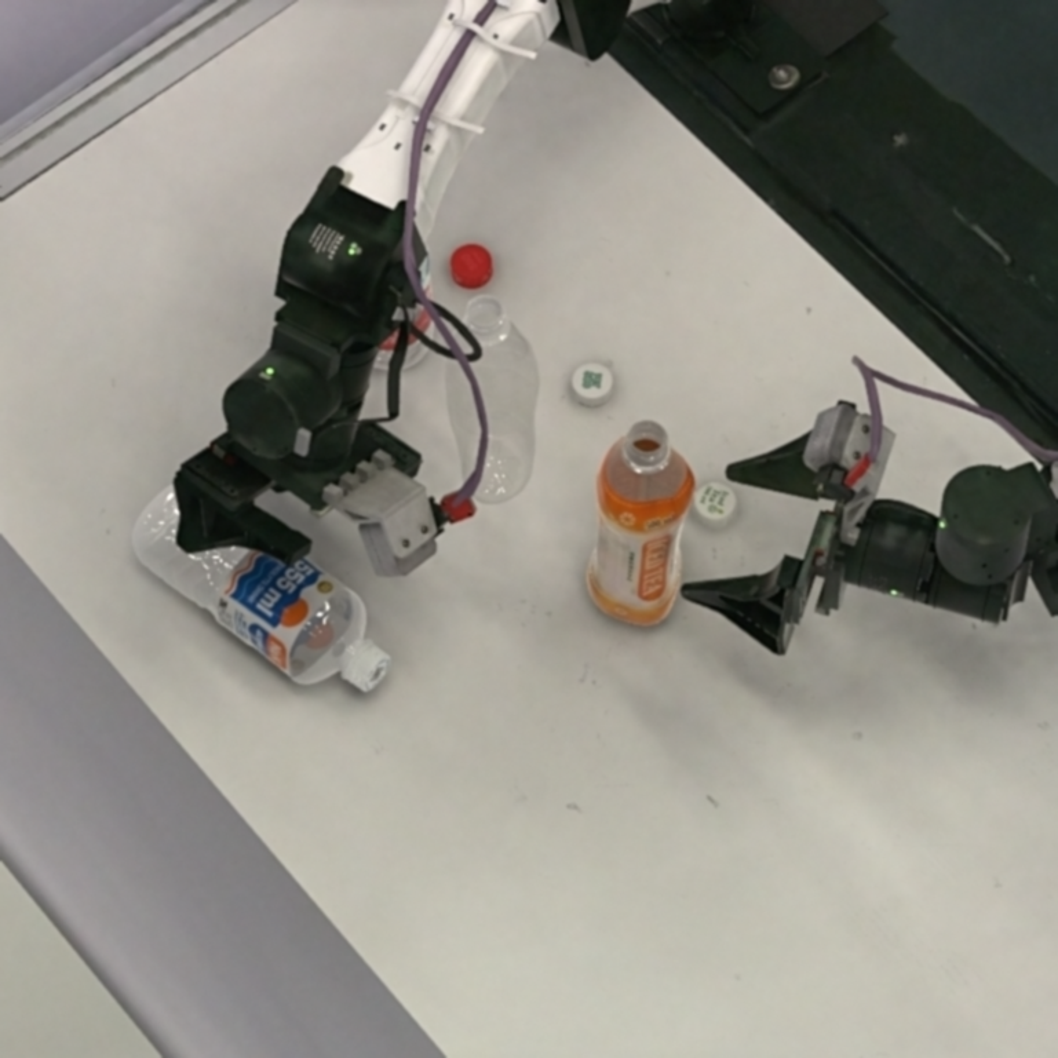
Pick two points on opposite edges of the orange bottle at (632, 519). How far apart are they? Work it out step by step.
Real size ≈ 5.7 cm
Edge pixels: (597, 514), (681, 528)
Size in the image = √((681 - 597)² + (528 - 514)²) = 85 px
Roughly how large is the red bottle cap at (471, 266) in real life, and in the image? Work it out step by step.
Real size ≈ 3.3 cm
Edge pixels: (471, 244), (471, 288)
Size in the image = 288 - 244 = 44 px
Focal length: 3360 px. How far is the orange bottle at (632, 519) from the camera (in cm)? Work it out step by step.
Depth = focal length × real size / size in the image = 3360 × 5.7 / 85 = 225.3 cm
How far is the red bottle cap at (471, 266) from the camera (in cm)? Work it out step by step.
Depth = focal length × real size / size in the image = 3360 × 3.3 / 44 = 252.0 cm
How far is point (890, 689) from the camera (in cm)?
231.1
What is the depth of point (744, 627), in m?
2.214
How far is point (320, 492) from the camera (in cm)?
220.1
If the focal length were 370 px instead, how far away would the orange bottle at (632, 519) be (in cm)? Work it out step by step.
Depth = focal length × real size / size in the image = 370 × 5.7 / 85 = 24.8 cm
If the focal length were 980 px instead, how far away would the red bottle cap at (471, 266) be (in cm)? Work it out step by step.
Depth = focal length × real size / size in the image = 980 × 3.3 / 44 = 73.5 cm
